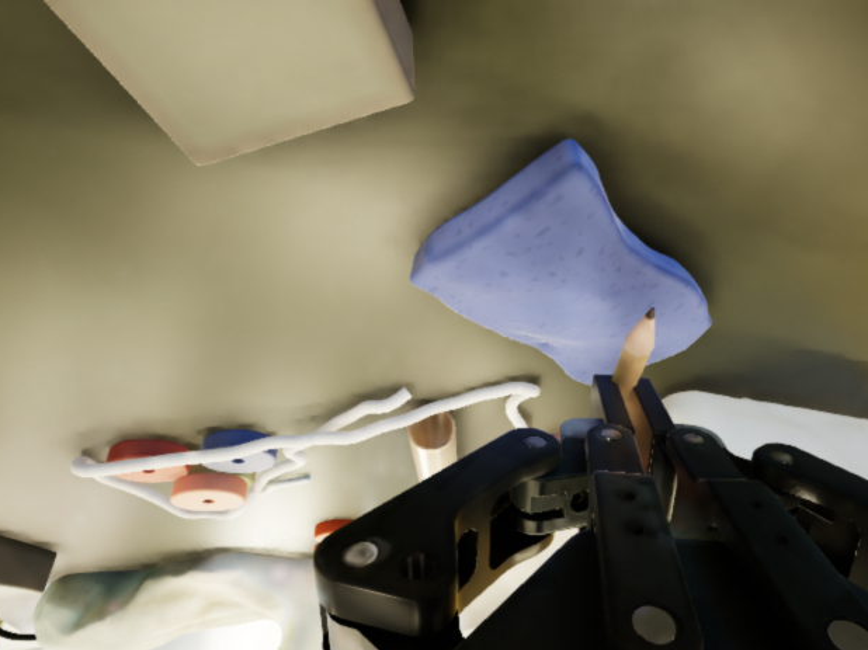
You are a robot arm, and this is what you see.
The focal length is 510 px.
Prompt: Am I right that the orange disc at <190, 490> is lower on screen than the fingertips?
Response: Yes.

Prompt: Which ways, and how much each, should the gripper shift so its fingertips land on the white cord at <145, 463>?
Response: My fingers reach the white cord at <145, 463> once I move 0.214 m to the left, 0.062 m down and 0.051 m forward.

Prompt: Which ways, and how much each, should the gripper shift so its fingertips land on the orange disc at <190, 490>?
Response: My fingers reach the orange disc at <190, 490> once I move 0.207 m to the left, 0.088 m down and 0.067 m forward.

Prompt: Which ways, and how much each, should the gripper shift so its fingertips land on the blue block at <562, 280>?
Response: My fingers reach the blue block at <562, 280> once I move 0.019 m to the left, 0.039 m up and 0.011 m forward.

